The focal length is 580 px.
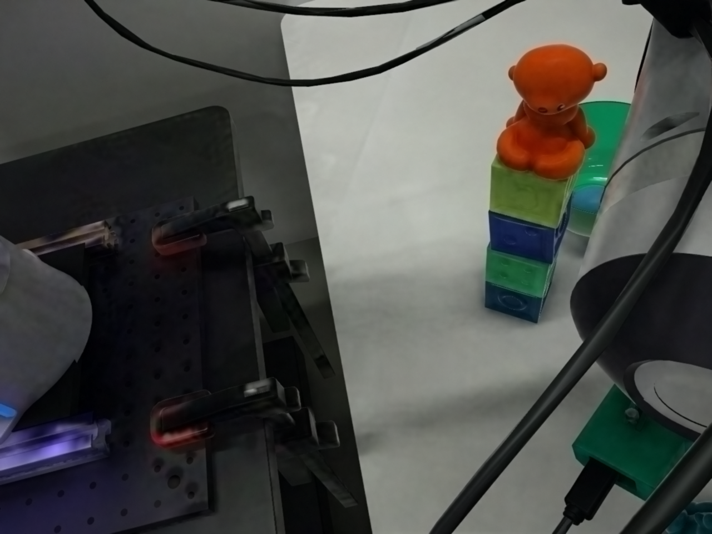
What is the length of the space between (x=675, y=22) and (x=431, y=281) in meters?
0.45

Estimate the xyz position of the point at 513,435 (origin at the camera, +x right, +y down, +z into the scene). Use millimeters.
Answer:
(35, 37, 129)

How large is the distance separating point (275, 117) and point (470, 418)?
0.79m

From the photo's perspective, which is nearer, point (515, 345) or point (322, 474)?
point (515, 345)

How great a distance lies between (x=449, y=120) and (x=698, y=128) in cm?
59.3

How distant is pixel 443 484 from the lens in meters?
0.51

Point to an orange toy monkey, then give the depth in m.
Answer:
(538, 128), 0.391 m

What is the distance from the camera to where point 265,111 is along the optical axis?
112.6 centimetres

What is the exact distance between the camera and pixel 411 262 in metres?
0.64

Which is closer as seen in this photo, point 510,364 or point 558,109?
point 558,109

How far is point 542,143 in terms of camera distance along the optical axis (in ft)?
1.29

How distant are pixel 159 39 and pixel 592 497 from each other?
0.96 metres

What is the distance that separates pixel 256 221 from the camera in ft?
1.75

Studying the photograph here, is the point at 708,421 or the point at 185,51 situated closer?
the point at 708,421

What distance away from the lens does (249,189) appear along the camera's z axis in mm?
1290

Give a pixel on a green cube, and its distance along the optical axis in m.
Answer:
[534,280], 0.518 m

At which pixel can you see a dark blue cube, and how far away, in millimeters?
(504, 299), 570 millimeters

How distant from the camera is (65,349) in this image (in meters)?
0.46

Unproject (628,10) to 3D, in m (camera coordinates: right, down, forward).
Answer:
(0.379, -0.357, 0.809)

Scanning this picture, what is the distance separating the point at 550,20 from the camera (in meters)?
0.83
